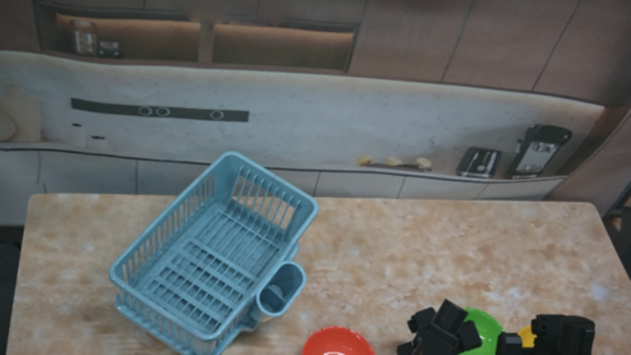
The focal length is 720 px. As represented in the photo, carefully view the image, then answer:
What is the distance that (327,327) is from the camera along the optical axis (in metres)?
1.64

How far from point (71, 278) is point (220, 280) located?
0.34 m

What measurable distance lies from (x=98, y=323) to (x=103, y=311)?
0.03 metres

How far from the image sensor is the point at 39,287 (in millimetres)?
1632

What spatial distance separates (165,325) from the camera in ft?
5.17

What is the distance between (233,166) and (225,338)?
419mm

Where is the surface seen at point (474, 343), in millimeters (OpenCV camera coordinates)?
(349, 364, 1580)

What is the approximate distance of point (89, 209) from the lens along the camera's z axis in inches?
70.36

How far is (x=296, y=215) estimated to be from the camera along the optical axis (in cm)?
172.6

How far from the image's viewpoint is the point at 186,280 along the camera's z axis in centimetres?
165.4

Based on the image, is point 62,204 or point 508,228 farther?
point 508,228

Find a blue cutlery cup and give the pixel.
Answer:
(274, 297)

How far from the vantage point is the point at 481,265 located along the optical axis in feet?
6.28

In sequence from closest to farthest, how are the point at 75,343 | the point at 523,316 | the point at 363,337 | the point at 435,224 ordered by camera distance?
1. the point at 75,343
2. the point at 363,337
3. the point at 523,316
4. the point at 435,224

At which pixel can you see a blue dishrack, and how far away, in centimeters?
(196, 271), 168.7 centimeters

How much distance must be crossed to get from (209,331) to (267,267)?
21.7 centimetres

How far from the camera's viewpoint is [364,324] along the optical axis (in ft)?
5.69

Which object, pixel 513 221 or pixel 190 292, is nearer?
pixel 190 292

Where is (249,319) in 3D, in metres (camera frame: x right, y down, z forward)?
(-0.153, 0.328, 1.663)
